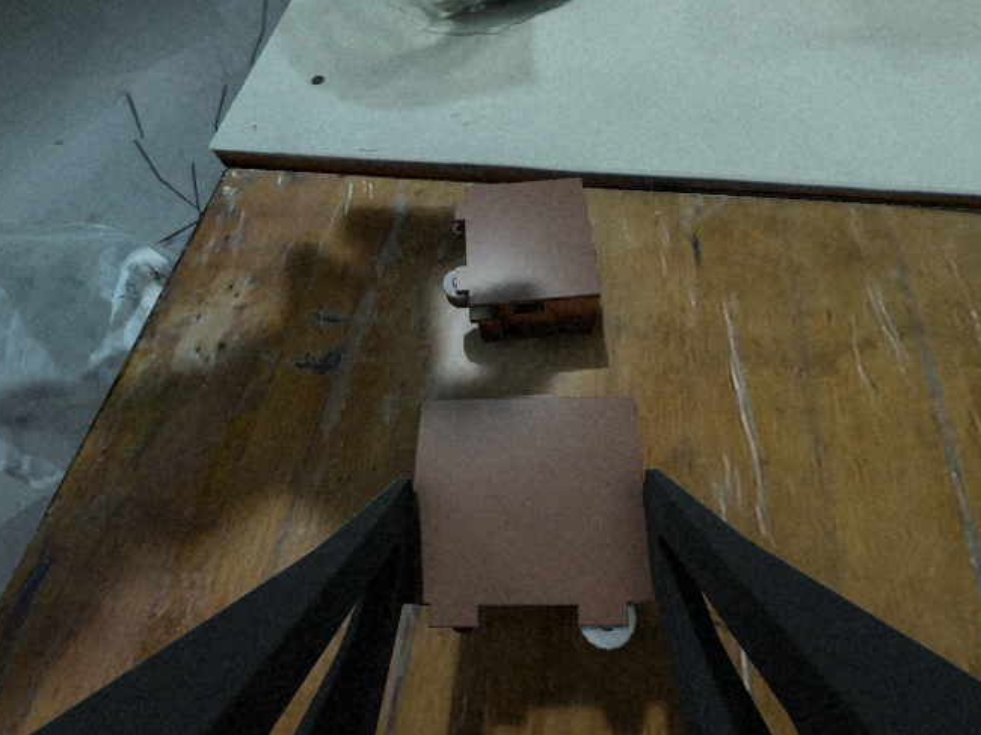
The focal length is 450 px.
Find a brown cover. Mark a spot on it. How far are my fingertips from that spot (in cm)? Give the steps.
Where the fingertips would meet: pixel (527, 496), depth ~ 11.0 cm
Brown cover: pixel (480, 480), depth ~ 11.2 cm
Ahead = object depth - fingertip depth = 11.2 - 11.0 = 0.2 cm
Right of the fingertips ~ -1.2 cm
Down from the fingertips ~ -0.3 cm
Straight-line distance = sqrt(ahead**2 + right**2 + down**2) = sqrt(0.2**2 + (-1.2)**2 + (-0.3)**2) = 1.3 cm
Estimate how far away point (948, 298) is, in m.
0.194
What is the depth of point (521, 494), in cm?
11.0
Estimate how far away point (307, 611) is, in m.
0.060
